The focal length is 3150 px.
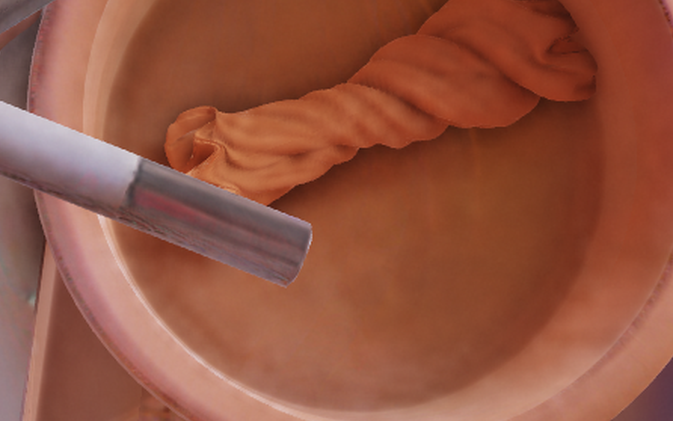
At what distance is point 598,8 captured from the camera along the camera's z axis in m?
1.506

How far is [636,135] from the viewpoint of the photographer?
4.937 feet

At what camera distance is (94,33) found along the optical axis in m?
1.404

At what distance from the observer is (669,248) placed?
4.667ft

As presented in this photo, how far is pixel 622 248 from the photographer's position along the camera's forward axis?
1.495 metres

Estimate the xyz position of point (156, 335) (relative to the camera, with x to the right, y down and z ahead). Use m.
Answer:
(-0.080, 0.055, 1.390)

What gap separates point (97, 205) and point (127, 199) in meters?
0.013

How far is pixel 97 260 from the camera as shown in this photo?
139.1cm

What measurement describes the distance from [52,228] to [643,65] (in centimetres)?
29.4

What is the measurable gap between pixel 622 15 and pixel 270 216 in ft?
0.919

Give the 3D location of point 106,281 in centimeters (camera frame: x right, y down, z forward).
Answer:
(-10.2, 3.1, 139.0)

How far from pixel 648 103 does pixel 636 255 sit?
2.89 inches

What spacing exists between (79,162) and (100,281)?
140mm

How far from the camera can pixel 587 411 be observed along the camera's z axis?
4.604 feet

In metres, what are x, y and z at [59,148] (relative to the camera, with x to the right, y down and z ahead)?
(-0.110, -0.025, 1.258)

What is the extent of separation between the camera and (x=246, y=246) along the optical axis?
126.8 cm

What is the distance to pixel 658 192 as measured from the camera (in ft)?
4.803
